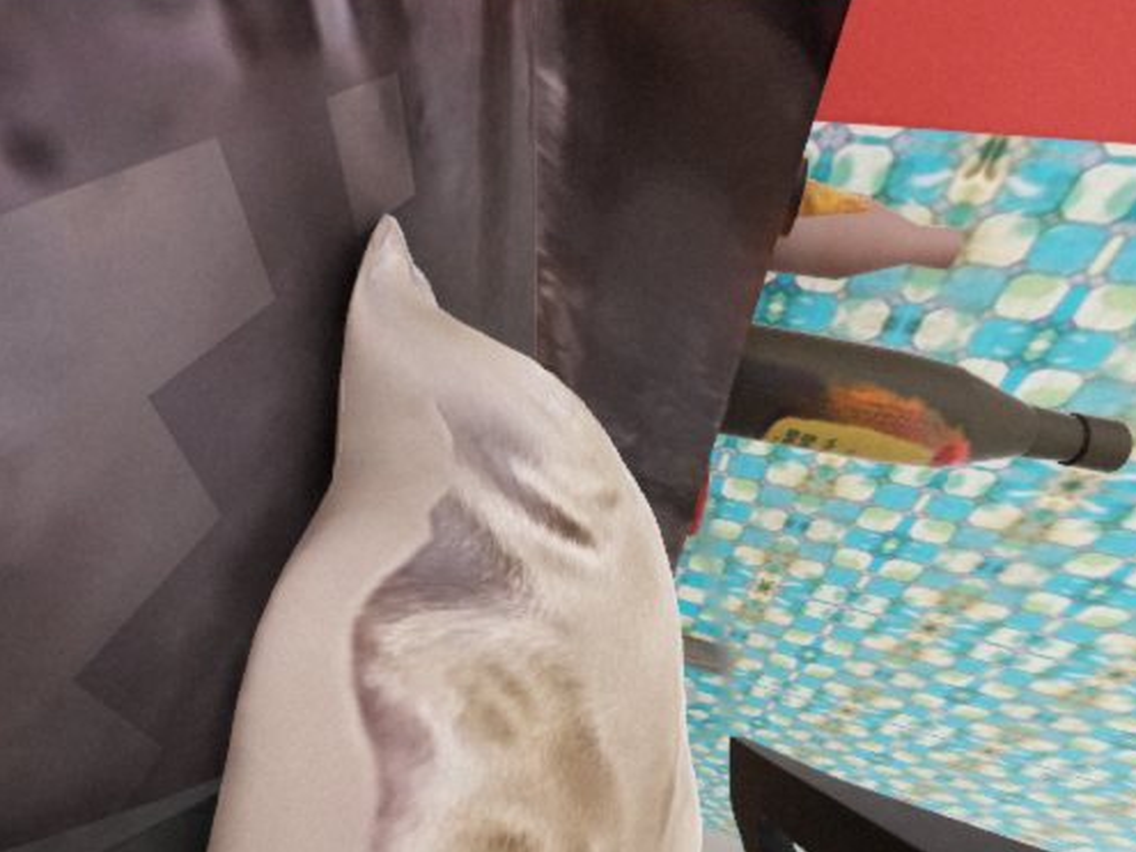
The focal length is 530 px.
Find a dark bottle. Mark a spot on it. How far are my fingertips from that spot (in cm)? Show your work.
Where the fingertips would meet: at (514, 773), depth ≈ 11.0 cm
Dark bottle: at (811, 403), depth ≈ 32.4 cm
Forward = object depth − fingertip depth = 32.4 − 11.0 = 21.4 cm
Right of the fingertips ≈ 17.1 cm
Down from the fingertips ≈ -6.8 cm
Total distance = √(forward² + right² + down²) = √(21.4² + 17.1² + (-6.8)²) = 28.2 cm
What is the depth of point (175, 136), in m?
0.083
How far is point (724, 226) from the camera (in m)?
0.268
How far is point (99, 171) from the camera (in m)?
0.073
